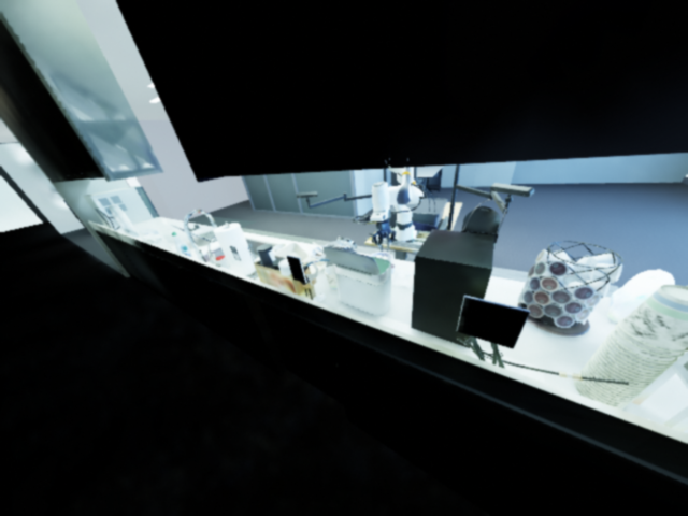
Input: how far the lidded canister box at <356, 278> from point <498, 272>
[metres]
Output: 2.321
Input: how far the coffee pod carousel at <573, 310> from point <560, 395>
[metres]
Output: 0.335
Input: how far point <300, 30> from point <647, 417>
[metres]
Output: 1.160
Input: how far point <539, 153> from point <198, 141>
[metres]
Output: 0.920
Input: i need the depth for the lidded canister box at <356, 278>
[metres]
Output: 0.837
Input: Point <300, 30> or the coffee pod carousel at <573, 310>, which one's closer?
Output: point <300, 30>
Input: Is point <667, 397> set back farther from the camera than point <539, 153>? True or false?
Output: true
